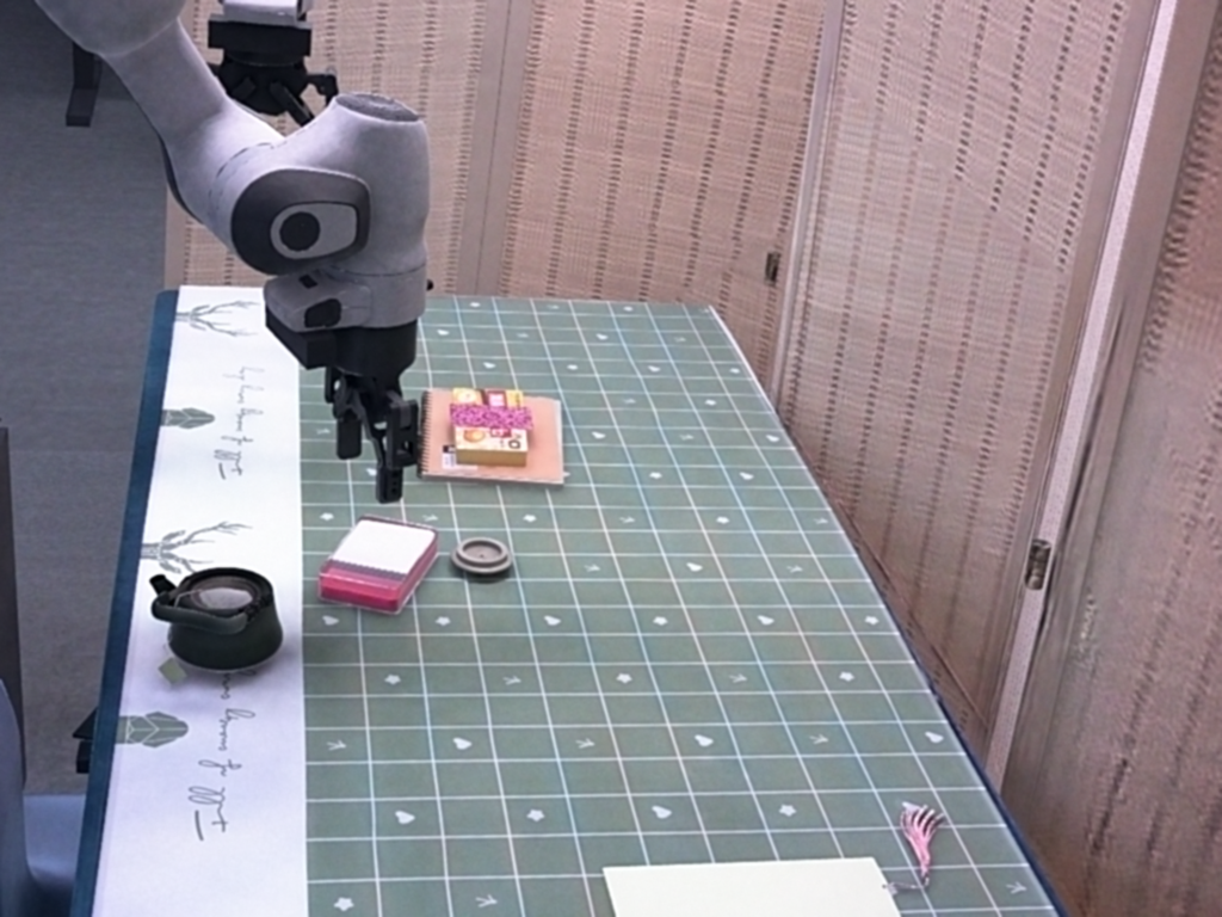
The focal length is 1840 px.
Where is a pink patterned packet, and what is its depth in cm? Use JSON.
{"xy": [495, 413], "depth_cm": 198.7}
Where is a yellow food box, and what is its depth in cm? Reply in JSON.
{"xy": [491, 443], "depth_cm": 192.3}
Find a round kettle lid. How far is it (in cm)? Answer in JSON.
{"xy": [471, 551], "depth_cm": 174.7}
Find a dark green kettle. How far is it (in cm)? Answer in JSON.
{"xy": [205, 641], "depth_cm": 151.2}
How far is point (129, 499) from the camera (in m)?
1.80
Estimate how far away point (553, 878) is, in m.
1.34
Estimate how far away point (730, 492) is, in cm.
193.9
